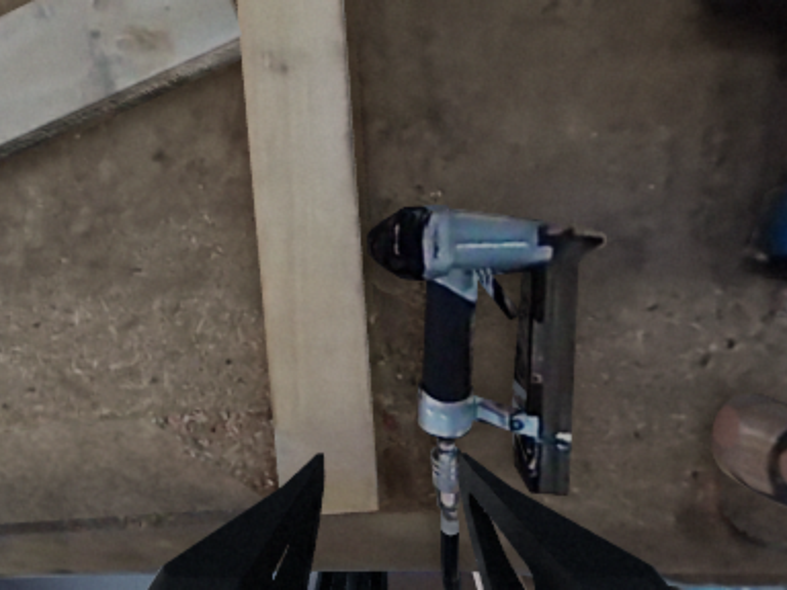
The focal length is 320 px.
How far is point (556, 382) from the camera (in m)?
0.232
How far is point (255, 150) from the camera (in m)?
0.237
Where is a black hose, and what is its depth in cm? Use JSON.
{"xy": [451, 576], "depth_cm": 26.0}
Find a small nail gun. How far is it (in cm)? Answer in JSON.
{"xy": [437, 246], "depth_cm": 20.8}
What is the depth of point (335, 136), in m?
0.235
